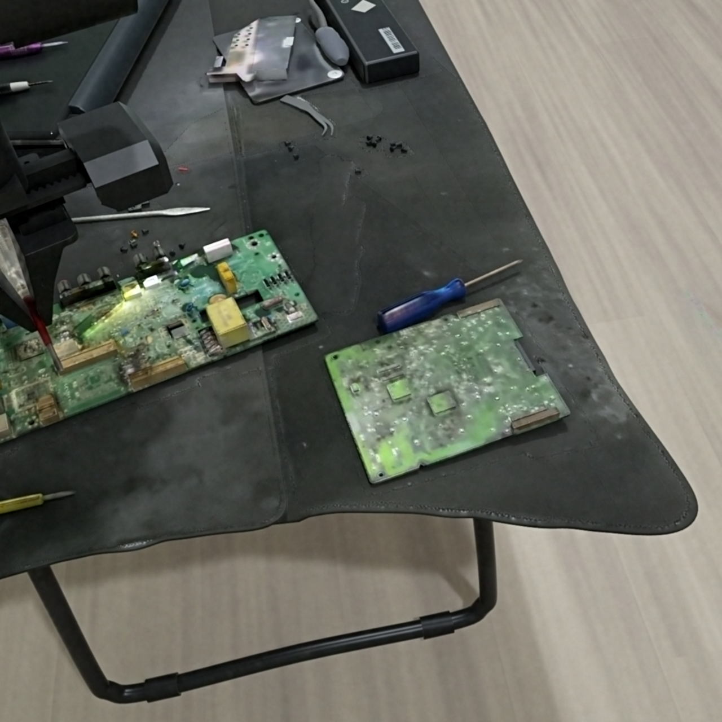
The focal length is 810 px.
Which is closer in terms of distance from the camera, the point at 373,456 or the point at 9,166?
the point at 9,166

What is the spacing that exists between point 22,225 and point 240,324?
0.144 meters

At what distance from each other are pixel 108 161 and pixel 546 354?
0.910ft

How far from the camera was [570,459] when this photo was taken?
17.82 inches

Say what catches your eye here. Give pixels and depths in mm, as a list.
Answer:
- silver metal bracket (273, 65): 727 mm
- large green circuit board (104, 313): 544 mm
- blue handled screwdriver (404, 315): 514 mm
- small green circuit board (420, 396): 481 mm

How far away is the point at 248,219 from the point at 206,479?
23.1cm

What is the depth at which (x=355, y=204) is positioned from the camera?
2.007ft

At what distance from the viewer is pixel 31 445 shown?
1.580 ft

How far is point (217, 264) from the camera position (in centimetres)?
56.7

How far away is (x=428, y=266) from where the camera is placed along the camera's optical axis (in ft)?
1.842

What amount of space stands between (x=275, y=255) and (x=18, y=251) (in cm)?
18.8

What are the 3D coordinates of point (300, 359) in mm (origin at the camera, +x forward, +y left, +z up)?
(513, 38, 1)

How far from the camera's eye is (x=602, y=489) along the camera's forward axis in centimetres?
44.0

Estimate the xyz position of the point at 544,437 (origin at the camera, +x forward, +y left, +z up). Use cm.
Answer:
(46.0, -10.4, -4.4)

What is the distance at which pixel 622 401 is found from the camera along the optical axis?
47.7 centimetres

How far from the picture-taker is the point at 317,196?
2.039 ft

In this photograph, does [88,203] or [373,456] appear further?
[88,203]
